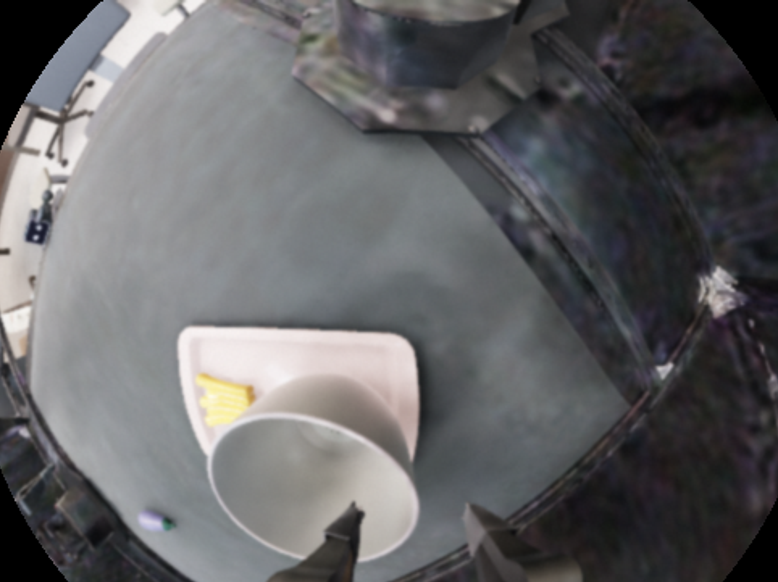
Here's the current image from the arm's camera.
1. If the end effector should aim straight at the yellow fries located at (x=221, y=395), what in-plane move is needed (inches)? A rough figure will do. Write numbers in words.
Left: seven inches and up: one inch.
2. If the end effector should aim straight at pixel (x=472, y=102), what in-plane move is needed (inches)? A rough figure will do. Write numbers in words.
Right: two inches and up: ten inches.
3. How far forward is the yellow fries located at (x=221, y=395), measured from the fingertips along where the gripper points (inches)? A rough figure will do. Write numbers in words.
Four inches.
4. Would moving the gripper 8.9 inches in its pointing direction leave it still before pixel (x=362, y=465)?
No.
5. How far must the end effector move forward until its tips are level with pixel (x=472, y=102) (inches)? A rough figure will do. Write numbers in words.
Two inches.
